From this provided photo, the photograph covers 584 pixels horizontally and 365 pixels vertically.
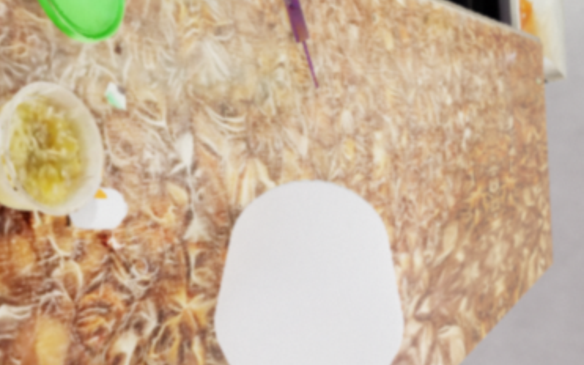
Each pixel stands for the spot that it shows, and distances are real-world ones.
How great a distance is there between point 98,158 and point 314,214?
6.22 inches

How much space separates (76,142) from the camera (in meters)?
0.381

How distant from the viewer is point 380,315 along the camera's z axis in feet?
1.377

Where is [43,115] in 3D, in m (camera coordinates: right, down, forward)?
(-0.140, -0.039, 0.362)

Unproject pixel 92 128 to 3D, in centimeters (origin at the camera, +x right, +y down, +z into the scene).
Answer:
(-11.6, -3.2, 37.6)

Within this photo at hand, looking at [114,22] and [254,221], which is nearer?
[114,22]

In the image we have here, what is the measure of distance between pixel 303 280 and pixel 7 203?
183mm

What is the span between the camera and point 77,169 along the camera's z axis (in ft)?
1.246

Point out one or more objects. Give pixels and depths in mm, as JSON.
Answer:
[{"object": "white round lamp", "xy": [310, 276], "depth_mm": 409}]

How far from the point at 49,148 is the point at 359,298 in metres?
0.208

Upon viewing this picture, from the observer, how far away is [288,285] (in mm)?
410

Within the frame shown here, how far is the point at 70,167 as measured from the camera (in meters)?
0.375

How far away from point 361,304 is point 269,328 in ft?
0.194

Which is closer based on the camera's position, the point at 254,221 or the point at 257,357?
the point at 257,357

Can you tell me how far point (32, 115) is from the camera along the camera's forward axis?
1.164 ft

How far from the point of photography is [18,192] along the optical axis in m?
0.330

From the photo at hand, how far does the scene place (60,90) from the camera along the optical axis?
35.7 centimetres

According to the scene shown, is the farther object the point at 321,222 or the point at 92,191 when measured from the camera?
the point at 321,222
